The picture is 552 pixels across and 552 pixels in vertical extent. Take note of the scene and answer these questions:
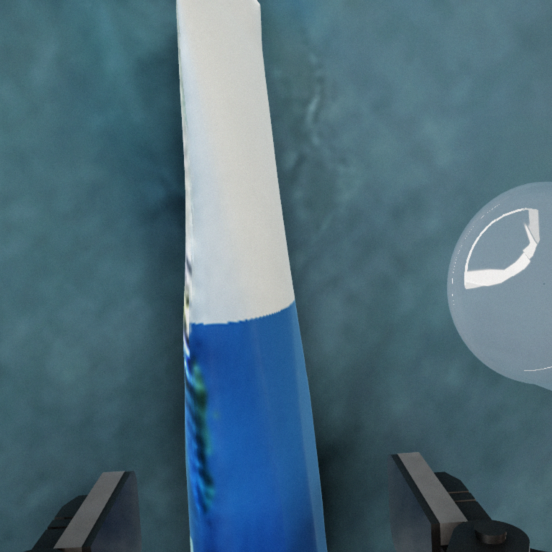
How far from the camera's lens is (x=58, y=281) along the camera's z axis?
169 mm

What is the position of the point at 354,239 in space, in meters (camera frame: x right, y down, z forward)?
(0.022, -0.010, 0.181)

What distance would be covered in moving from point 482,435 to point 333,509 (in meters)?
0.050

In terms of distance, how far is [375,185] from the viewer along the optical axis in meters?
0.181

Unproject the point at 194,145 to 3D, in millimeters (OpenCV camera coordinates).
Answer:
(-16, -26, 126)

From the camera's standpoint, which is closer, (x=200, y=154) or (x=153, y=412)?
(x=200, y=154)

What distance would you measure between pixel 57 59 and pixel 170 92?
30 mm

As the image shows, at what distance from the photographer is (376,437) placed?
185 mm

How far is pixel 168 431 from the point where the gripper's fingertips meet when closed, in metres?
0.041

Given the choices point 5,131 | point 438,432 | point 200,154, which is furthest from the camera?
point 438,432

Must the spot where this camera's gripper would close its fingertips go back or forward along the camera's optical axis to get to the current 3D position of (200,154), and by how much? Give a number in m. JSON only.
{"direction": "back", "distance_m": 0.021}

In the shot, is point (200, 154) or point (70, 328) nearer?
point (200, 154)

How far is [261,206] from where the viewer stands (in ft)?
0.457

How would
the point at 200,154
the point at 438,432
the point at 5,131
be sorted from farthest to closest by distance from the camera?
the point at 438,432
the point at 5,131
the point at 200,154

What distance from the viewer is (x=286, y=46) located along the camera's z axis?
0.175 meters

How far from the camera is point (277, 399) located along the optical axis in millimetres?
141

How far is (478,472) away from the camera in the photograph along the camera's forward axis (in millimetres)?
190

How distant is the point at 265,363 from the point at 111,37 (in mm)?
96

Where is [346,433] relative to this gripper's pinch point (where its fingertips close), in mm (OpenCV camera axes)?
(23, -8, 37)

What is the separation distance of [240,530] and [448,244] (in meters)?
0.098

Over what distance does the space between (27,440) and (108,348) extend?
0.107ft

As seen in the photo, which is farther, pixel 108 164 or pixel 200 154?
pixel 108 164

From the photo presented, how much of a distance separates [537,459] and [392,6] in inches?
5.51

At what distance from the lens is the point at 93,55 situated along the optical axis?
16.7 cm

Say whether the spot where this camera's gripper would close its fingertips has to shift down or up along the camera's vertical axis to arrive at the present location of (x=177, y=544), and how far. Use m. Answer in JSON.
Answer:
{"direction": "down", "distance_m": 0.022}

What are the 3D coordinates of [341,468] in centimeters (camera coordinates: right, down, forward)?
(1.9, 5.6, 18.4)

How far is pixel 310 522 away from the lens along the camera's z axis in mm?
150
